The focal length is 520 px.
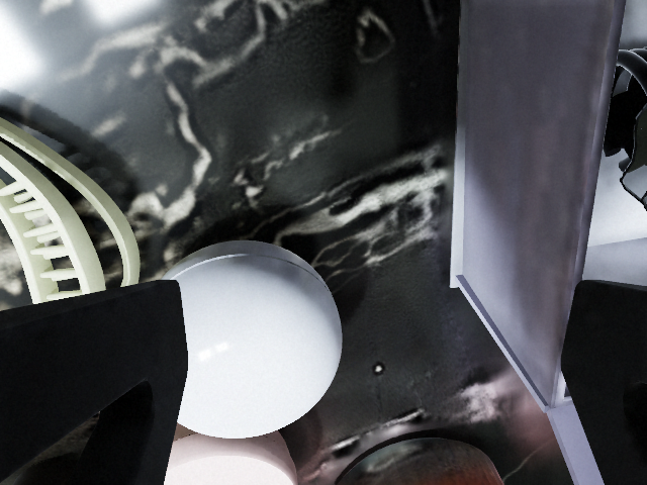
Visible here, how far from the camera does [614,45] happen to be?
7.6cm

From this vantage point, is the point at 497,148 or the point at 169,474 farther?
the point at 169,474

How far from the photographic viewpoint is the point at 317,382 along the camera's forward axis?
0.412 feet

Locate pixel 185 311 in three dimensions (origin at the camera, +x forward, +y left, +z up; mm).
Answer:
(114, 31, -15)

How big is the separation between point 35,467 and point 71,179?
0.111 metres

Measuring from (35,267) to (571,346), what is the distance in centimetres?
11.3

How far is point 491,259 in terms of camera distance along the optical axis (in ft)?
0.438

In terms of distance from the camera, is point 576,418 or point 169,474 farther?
point 169,474

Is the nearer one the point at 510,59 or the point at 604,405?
the point at 604,405

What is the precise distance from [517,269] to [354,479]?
11.4cm

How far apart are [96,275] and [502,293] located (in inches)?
3.84

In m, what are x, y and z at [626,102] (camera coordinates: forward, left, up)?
(0.133, -0.078, 0.036)

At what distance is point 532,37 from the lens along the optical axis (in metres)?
0.096

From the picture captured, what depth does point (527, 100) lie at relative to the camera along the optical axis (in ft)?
0.333

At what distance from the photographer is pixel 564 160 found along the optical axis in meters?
0.091

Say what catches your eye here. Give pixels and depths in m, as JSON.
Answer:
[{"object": "pale yellow-green hair clip", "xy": [81, 245], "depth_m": 0.114}]

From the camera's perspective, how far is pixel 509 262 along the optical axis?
4.83 inches

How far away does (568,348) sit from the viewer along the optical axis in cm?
7.1
